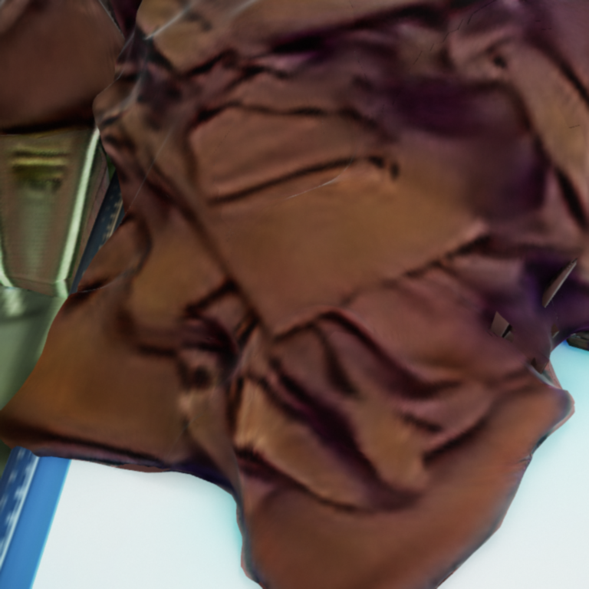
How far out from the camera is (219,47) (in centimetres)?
30.0

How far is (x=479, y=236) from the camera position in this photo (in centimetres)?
22.9

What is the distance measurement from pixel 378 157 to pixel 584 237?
84 millimetres

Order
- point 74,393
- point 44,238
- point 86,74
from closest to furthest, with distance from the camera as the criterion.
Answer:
point 74,393 < point 44,238 < point 86,74

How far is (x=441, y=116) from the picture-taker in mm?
256

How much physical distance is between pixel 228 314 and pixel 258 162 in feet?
0.205

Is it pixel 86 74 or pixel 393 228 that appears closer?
pixel 393 228

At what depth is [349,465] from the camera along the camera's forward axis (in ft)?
0.693

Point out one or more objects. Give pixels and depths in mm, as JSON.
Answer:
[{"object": "crumpled brown fabric", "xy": [337, 419], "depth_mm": 218}]

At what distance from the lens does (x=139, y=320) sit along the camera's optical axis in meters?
0.275

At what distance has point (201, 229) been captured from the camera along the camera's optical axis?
28.5cm

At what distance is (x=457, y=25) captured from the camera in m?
0.251

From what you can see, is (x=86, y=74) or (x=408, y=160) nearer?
(x=408, y=160)

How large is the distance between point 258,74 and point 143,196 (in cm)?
7.9

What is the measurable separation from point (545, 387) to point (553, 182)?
0.070 meters

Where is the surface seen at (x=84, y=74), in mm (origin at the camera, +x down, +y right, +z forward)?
(-137, -130, 420)

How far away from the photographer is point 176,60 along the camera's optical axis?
319mm

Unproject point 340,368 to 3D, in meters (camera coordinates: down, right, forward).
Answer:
(0.026, 0.016, 0.236)
